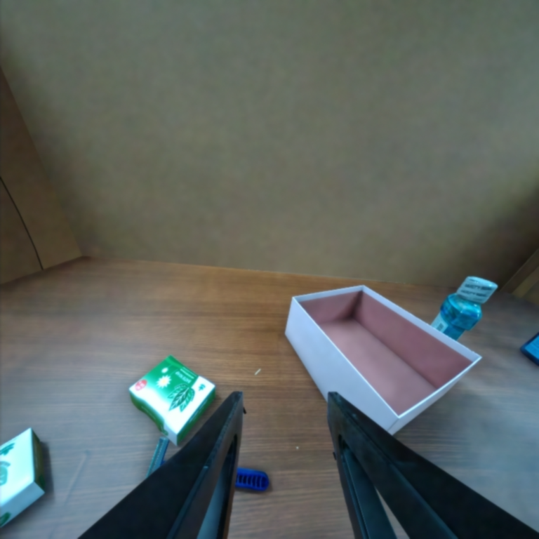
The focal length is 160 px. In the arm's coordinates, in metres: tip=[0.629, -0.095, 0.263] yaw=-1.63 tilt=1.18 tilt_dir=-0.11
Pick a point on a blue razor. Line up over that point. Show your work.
Blue razor: at (257, 477)
Going straight down, the gripper lands at: (253, 511)
Gap right in the image: about 0.003 m
Gap up in the image: about 0.019 m
Image right, in the arm's axes = (cos(yaw), sin(yaw)) = (cos(-1.63), sin(-1.63)) = (-0.059, -0.998)
Image up, in the arm's axes = (-sin(yaw), cos(yaw)) = (0.998, -0.059)
Move = gap right * image right + gap up * image up = 0.003 * (-0.059, -0.998) + 0.019 * (0.998, -0.059) = (0.019, -0.004) m
Target = tip + move = (0.629, -0.095) + (0.019, -0.004) = (0.648, -0.099) m
Length of the move = sqrt(0.019^2 + (-0.004)^2) = 0.019 m
Already lined up (within 0.02 m)? 0.019 < 0.02, so yes
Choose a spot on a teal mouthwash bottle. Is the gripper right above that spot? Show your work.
Teal mouthwash bottle: at (464, 318)
Going straight down, the gripper lands at: (253, 511)
Gap right in the image: about 0.302 m
Gap up in the image: about 0.155 m
Image right, in the arm's axes = (cos(yaw), sin(yaw)) = (cos(-1.63), sin(-1.63)) = (-0.059, -0.998)
Image up, in the arm's axes = (-sin(yaw), cos(yaw)) = (0.998, -0.059)
Move = gap right * image right + gap up * image up = 0.302 * (-0.059, -0.998) + 0.155 * (0.998, -0.059) = (0.137, -0.311) m
Target = tip + move = (0.629, -0.095) + (0.137, -0.311) = (0.766, -0.406) m
Length of the move = sqrt(0.137^2 + (-0.311)^2) = 0.340 m
Lined up (within 0.02 m)? 0.340 >= 0.02, so no
